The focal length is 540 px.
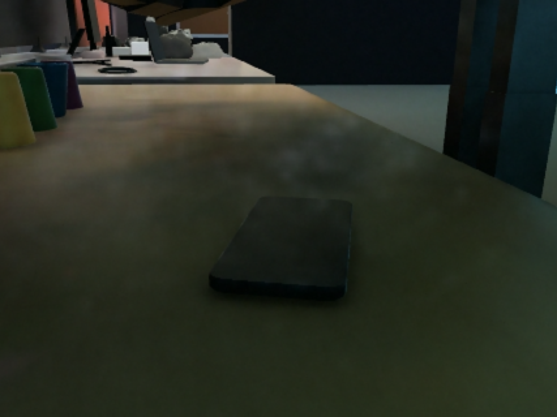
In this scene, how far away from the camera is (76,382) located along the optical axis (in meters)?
0.21

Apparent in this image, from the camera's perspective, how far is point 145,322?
0.833 ft

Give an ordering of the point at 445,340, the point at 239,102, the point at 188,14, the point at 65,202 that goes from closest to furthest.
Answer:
the point at 445,340 < the point at 65,202 < the point at 188,14 < the point at 239,102

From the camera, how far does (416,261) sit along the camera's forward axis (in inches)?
12.89

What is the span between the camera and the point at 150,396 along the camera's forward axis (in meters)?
0.20

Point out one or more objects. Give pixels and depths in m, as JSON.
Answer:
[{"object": "phone", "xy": [318, 228], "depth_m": 0.357}]

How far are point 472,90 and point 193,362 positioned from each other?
0.67 m

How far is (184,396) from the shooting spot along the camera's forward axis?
20.2 centimetres

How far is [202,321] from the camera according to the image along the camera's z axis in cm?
25.6

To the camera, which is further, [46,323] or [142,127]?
[142,127]

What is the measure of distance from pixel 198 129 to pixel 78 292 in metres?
0.52

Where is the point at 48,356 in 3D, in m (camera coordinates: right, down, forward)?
(-0.096, 0.062, 0.226)

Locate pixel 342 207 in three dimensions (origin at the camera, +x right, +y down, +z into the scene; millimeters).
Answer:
(47, 0, 401)

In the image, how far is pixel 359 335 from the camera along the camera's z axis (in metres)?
0.24

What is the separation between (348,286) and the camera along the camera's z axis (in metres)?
0.29

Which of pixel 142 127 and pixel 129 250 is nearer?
pixel 129 250

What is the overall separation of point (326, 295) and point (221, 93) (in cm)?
106.0

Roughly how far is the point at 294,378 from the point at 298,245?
122 millimetres
